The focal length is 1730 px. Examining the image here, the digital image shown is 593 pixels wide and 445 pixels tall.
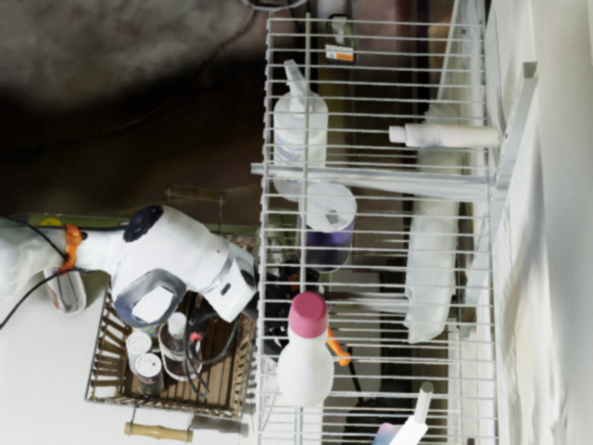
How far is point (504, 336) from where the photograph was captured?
2.290m

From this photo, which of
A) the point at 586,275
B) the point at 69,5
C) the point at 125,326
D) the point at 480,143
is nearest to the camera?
the point at 586,275

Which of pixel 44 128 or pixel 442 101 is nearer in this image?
pixel 442 101

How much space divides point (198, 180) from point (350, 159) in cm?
36.3

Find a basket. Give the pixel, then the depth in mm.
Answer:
(149, 432), 2679 mm

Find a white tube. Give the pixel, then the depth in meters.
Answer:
[489, 133], 2.274 meters

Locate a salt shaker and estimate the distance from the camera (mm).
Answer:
(142, 344), 2797 mm

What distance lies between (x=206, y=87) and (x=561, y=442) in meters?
2.491

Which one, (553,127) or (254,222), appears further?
(254,222)

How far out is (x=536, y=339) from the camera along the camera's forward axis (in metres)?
2.012

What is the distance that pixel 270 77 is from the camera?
2.343 meters

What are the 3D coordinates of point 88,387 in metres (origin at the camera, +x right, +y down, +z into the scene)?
(-0.332, 0.263, 2.759)

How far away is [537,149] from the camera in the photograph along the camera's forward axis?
6.664ft

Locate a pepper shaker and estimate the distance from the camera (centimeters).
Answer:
(150,368), 277.7 centimeters

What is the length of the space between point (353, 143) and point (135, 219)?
1.627 meters

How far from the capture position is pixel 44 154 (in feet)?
13.480

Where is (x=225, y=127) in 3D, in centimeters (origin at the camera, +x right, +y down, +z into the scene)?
(-17.1, -22.9, 415.4)

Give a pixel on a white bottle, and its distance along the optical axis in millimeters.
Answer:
(306, 355), 2004 millimeters

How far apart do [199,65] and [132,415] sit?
1550 mm

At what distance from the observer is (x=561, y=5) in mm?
1886

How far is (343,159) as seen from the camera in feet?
13.371

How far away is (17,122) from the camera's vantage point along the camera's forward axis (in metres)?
4.147
